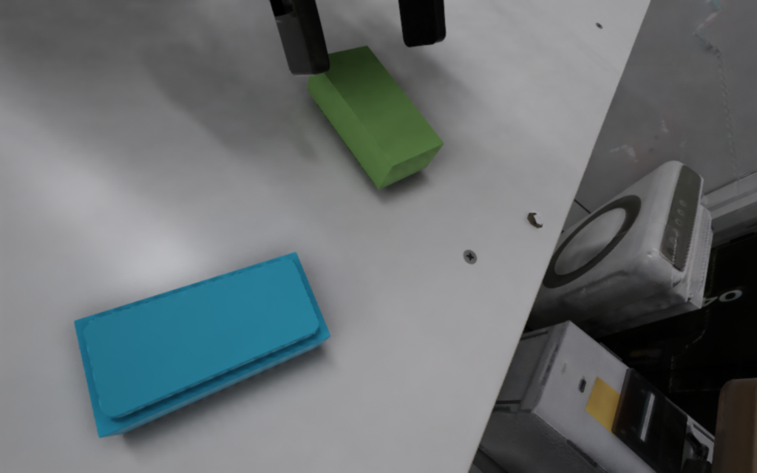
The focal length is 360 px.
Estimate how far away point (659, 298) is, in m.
0.835
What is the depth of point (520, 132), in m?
0.228
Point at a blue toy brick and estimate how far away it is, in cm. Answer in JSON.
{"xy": [271, 317], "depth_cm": 11.1}
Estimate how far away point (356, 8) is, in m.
0.228
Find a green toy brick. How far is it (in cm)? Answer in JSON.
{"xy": [375, 118], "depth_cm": 16.0}
